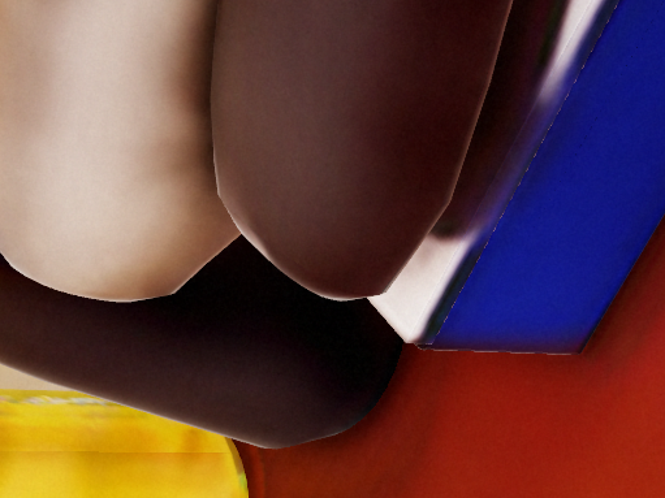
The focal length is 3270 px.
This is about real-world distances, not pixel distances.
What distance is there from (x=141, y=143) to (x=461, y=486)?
0.328ft

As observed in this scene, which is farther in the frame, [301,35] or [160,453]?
[160,453]

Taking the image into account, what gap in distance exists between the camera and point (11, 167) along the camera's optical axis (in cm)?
49.9

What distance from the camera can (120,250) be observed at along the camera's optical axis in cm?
50.0

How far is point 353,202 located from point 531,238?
4.6 cm

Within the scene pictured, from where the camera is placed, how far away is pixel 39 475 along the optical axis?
564 millimetres

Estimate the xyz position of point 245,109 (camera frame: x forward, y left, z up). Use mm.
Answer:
(485, 13, 21)

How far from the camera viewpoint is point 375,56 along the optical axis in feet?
1.53

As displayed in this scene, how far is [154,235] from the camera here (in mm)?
501

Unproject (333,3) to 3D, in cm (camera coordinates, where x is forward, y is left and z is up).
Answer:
(46.8, 0.0, 3.5)

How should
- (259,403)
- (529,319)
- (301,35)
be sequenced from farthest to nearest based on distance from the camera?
(259,403)
(529,319)
(301,35)

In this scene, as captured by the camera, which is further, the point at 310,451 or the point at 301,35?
the point at 310,451

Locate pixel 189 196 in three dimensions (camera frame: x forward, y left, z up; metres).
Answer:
(0.501, 0.022, 0.008)

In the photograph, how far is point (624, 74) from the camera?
1.625 feet

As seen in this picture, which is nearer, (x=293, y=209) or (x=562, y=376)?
(x=293, y=209)

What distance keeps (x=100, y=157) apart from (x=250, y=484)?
0.12 m

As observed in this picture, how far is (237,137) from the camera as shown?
488 millimetres

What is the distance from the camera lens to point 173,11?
0.49 metres

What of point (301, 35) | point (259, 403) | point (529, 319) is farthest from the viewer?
point (259, 403)

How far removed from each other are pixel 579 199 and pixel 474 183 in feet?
0.07

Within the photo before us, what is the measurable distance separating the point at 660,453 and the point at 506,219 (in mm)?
50

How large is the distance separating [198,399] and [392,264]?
0.08 meters

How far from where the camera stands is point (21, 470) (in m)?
0.56
